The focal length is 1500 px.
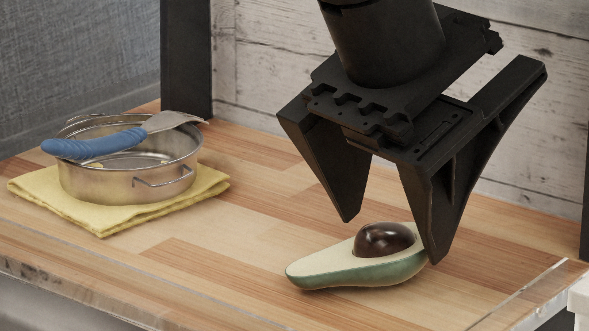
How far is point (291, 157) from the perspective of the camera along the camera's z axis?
3.402 ft

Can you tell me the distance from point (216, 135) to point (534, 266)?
0.945 ft

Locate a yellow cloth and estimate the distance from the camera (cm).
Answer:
(95, 219), 92.3 cm

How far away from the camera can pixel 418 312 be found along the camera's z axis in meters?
0.827

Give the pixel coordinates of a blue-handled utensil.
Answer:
(54, 147)

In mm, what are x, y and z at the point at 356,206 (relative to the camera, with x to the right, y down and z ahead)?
(37, 24, 886)

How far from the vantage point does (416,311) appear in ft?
2.719

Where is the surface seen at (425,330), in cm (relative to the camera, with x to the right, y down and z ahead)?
(7.0, 8.9, 80.9)

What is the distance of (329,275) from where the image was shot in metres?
0.829

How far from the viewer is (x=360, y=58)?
790 millimetres

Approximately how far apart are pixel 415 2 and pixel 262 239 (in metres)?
0.207

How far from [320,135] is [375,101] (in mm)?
70

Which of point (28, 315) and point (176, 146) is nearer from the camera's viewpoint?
point (28, 315)

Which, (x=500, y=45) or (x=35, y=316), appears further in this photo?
(x=35, y=316)

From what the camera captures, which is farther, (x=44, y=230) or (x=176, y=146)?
(x=176, y=146)

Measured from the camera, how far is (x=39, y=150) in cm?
104.9

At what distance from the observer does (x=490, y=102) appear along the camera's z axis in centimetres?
79.8

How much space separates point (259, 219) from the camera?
942mm

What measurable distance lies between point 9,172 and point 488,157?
35.8 cm
